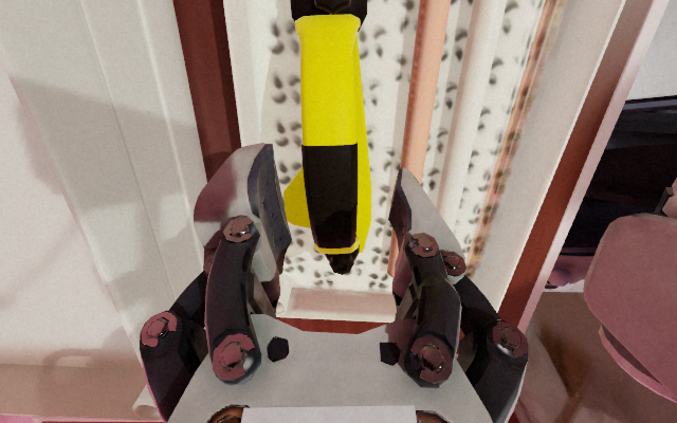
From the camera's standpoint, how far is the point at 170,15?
0.148 metres

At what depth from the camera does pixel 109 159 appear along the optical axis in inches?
4.42

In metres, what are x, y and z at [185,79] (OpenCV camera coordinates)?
(-0.093, -0.080, 0.165)

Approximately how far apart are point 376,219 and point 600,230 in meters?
0.677

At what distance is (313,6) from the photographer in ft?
0.402

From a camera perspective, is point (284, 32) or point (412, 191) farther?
point (284, 32)

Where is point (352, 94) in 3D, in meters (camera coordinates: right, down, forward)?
(0.006, -0.049, 0.113)

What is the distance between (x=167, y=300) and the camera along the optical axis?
15.6 cm

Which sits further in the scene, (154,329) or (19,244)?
(19,244)

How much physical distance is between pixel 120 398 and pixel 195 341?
0.158 m

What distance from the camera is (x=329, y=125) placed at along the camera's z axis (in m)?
0.112

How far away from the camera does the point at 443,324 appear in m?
0.061

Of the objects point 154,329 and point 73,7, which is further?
point 73,7

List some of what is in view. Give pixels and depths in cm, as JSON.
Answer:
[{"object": "white pipe", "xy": [473, 93], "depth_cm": 15.2}]

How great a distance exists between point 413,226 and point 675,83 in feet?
2.073

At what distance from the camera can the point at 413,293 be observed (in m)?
0.075

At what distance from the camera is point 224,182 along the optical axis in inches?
3.26

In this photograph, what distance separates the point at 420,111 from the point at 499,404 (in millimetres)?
139
